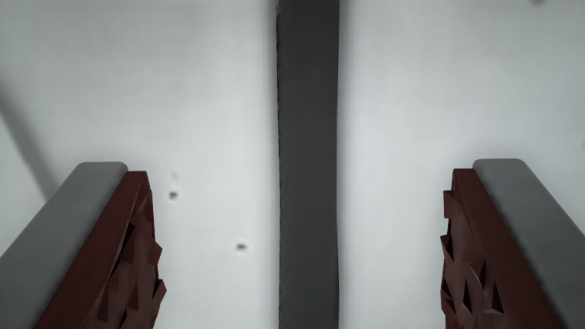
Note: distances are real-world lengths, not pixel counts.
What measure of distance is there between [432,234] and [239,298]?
0.111 feet

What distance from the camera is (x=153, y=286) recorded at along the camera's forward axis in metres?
0.075

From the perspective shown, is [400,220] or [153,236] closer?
[153,236]

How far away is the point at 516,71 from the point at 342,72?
0.083ft

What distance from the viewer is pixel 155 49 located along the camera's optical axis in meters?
0.102

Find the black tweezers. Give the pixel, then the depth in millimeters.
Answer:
(318, 146), 102 millimeters

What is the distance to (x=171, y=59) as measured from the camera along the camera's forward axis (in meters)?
0.102

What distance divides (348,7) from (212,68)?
0.071 feet

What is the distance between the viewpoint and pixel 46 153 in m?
0.108

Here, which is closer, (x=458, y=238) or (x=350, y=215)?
(x=458, y=238)

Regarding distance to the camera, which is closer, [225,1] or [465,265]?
[465,265]

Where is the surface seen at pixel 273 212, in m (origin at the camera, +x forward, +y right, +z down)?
(0.112, -0.003, 0.008)

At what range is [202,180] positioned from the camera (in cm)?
11.0

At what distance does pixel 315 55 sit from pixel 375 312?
1.88 inches

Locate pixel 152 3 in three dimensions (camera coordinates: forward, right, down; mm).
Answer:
(99, -20, -23)

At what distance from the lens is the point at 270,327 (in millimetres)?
121

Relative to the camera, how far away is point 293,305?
115mm

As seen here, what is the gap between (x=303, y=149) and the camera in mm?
102
